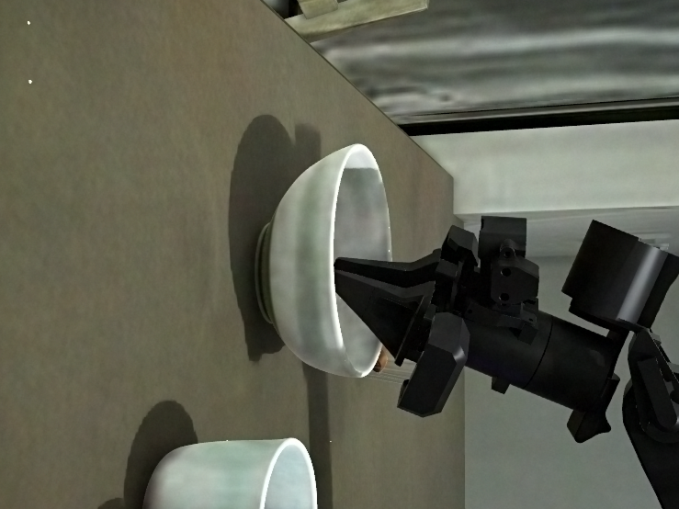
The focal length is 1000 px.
Q: Give me the range from the camera to pixel (235, 271). Report lengths in millimetres. Just the number.
A: 667
Q: Give me the range from the camera to pixel (356, 65). Report lengths in millimetres. Just the number.
A: 1473
Q: Give me the range from the camera to the white bowl located at (315, 217). Report lengths in millimetres. Just the number.
A: 641
Q: Give me the range from the camera to pixel (409, 152). Report lengths in millimetres. Just the number.
A: 1195
Q: Give me the range from the camera to pixel (105, 87). Report lengths in millimetres. Just the number.
A: 506
Q: Give me the range from the camera to pixel (275, 338). Report lengths in millimetres. Just the number.
A: 738
